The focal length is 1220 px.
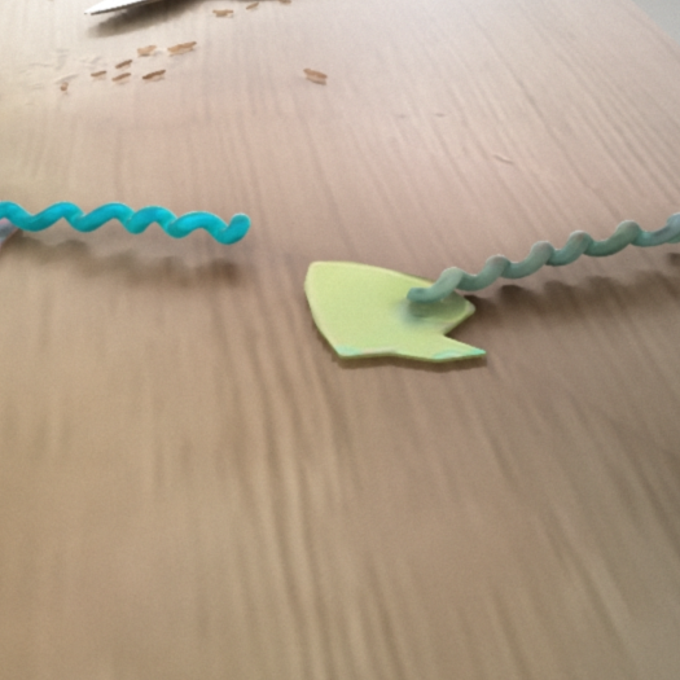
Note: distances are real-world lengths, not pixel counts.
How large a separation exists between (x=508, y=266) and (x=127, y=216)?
0.385 ft

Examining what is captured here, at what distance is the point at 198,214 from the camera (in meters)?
0.365

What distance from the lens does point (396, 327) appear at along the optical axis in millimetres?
330

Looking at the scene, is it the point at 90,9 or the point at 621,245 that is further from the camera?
the point at 90,9

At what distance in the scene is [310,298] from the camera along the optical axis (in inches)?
13.54

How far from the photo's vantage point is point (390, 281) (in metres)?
0.349

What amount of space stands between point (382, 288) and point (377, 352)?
0.104 ft

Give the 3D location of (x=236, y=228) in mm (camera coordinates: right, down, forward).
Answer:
(-31, -33, 362)

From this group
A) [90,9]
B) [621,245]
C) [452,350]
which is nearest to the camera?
[452,350]

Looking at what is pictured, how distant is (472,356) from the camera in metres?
0.318

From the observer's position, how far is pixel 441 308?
336 mm

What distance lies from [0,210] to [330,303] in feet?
0.375

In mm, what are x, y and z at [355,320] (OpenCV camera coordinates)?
(4, -5, 334)

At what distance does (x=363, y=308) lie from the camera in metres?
0.338

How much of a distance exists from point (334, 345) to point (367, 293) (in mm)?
26

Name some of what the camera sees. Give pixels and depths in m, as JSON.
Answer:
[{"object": "lime fish cutout", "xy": [378, 324], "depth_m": 0.332}]

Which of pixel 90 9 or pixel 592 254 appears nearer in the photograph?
pixel 592 254

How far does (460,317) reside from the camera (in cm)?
33.2
